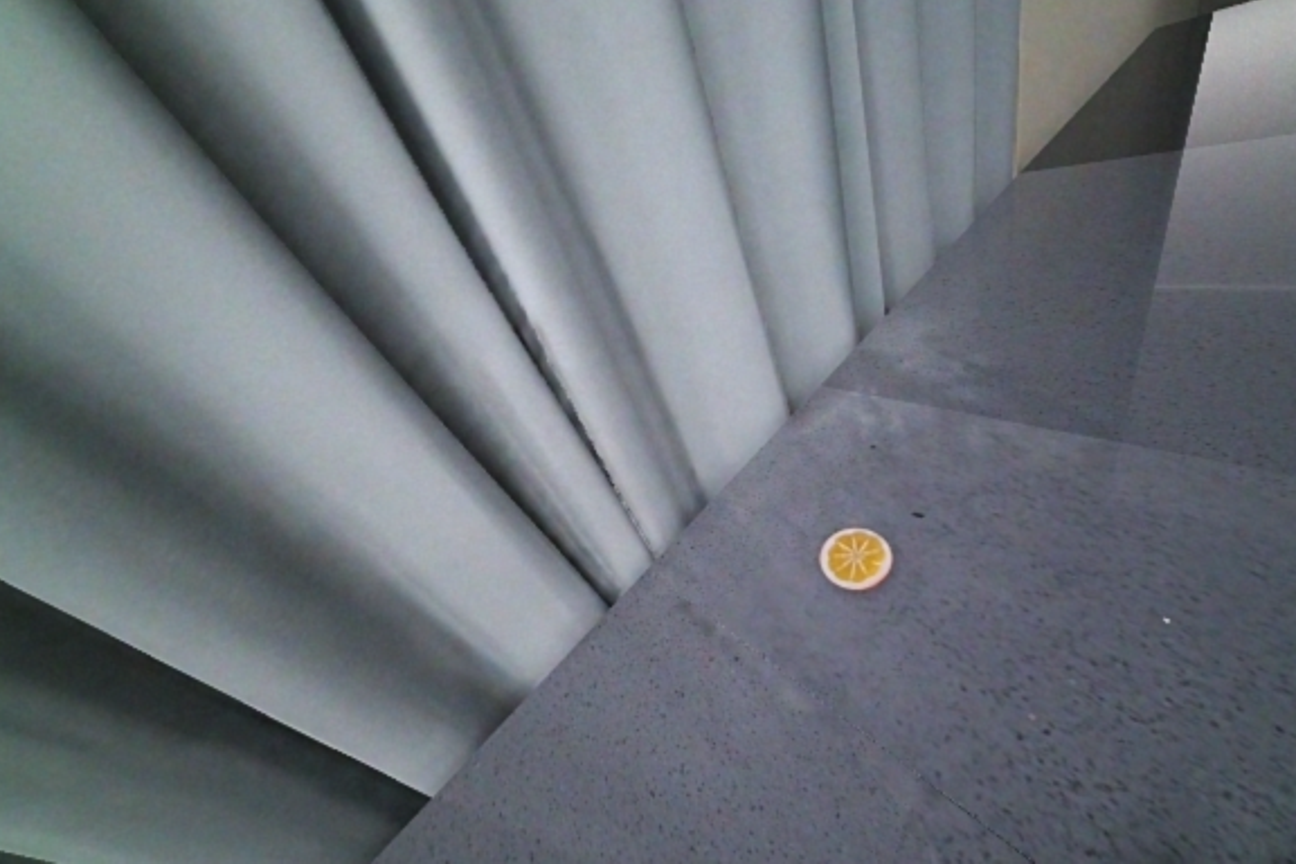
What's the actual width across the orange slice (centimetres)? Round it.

6 cm.

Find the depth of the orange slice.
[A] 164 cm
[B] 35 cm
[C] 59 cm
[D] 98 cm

[B] 35 cm

